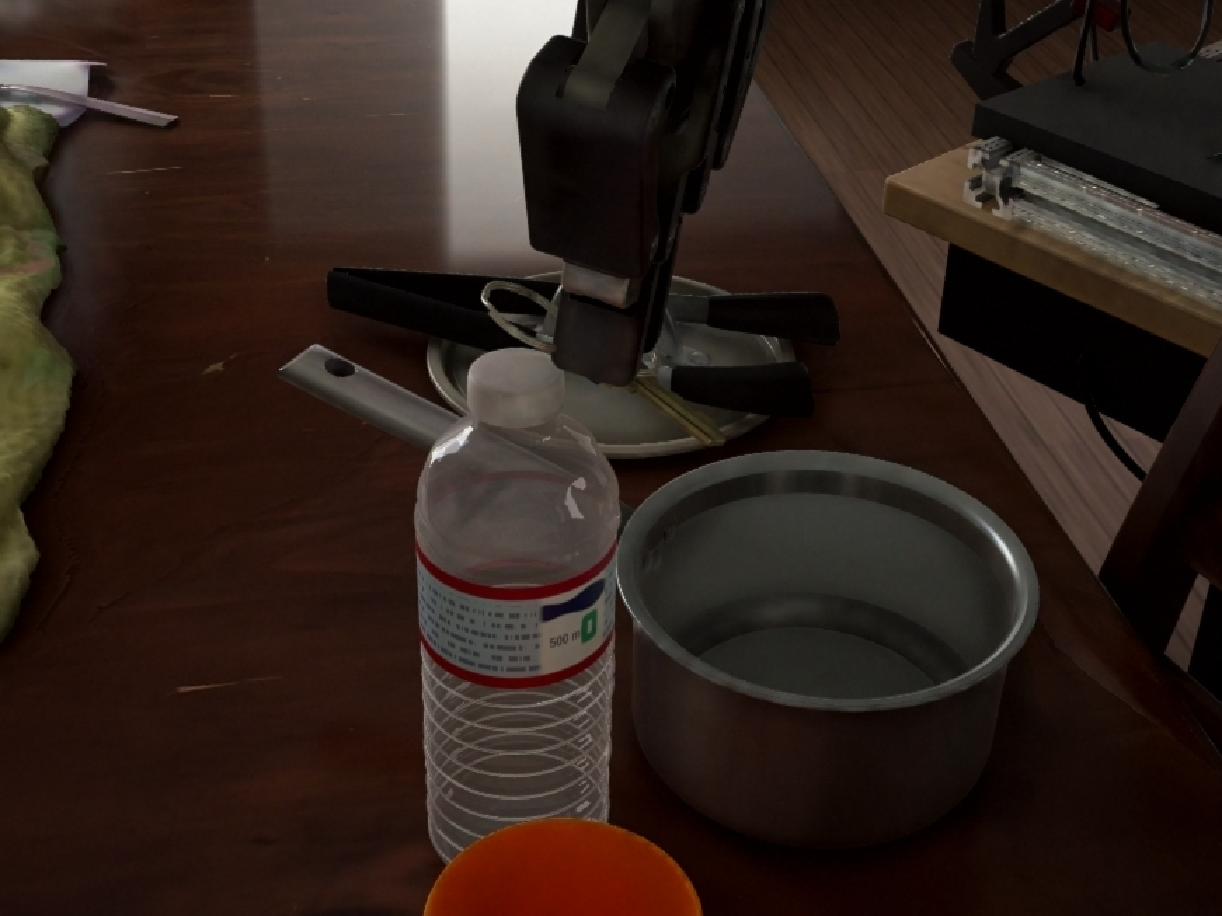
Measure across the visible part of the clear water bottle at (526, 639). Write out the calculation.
Actual size ≈ 6.1 cm
Edge pixels: (420, 639), (614, 639)
Size in pixels = 614 - 420 = 194 px
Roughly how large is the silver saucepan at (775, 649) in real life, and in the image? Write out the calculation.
Actual size ≈ 13.7 cm
Edge pixels: (633, 649), (1019, 649)
Size in pixels = 1019 - 633 = 386 px
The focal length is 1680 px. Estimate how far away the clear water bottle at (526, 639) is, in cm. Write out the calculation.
Distance from the camera = focal length · actual size / size in pixels = 1680 · 6.1 / 194 = 52.8 cm
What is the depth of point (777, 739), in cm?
57.1
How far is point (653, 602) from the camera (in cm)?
66.1
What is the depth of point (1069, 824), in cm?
62.3
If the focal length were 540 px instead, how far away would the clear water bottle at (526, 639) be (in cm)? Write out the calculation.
Distance from the camera = focal length · actual size / size in pixels = 540 · 6.1 / 194 = 17.0 cm
